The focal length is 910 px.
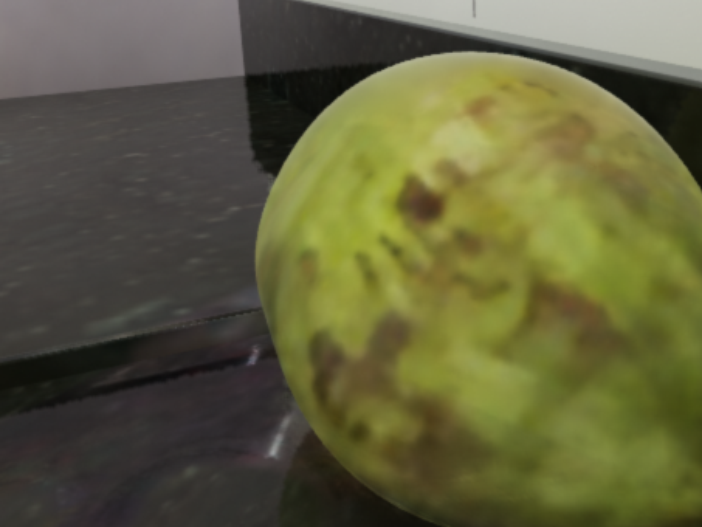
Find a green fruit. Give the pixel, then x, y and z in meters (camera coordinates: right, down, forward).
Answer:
[598,343], at (0.066, 0.021, 0.239)

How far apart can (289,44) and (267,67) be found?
4.44 inches

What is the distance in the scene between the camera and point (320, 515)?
0.323 m

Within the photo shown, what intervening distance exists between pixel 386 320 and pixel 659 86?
0.177 m

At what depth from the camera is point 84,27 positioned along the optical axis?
1.093 meters

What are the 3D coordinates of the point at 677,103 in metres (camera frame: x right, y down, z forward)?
(0.135, -0.066, 0.359)

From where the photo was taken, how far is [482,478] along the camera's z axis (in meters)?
0.266

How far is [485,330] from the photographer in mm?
257

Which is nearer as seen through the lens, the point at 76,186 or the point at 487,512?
the point at 487,512

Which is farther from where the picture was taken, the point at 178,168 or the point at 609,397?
the point at 178,168

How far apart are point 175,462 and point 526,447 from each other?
159 mm

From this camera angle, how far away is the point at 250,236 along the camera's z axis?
1.844 ft

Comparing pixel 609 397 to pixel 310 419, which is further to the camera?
pixel 310 419

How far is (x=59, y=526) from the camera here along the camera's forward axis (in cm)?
33.2

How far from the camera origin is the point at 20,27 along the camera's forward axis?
1073 mm

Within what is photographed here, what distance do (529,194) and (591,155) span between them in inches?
0.90

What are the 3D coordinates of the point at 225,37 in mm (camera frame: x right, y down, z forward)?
(-156, -286, 1148)

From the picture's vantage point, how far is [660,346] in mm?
233
